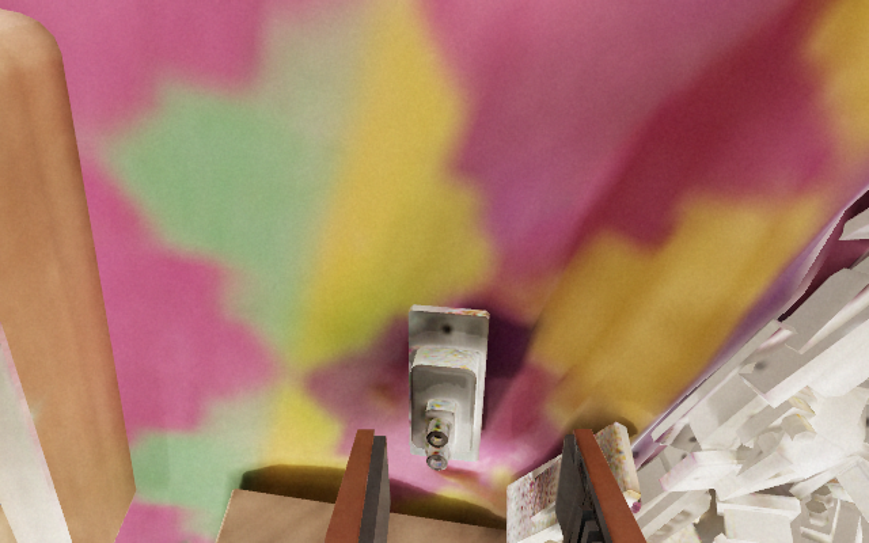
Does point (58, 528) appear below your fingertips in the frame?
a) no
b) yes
b)

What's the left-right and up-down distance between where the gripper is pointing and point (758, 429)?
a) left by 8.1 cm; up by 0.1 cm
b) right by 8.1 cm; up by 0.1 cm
b)

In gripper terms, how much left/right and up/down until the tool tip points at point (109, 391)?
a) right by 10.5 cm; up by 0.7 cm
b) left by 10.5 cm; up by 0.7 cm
b)

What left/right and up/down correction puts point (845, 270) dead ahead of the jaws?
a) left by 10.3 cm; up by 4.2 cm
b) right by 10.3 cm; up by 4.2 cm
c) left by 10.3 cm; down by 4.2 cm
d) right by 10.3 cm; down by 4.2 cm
b)

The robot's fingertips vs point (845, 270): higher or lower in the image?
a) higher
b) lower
b)

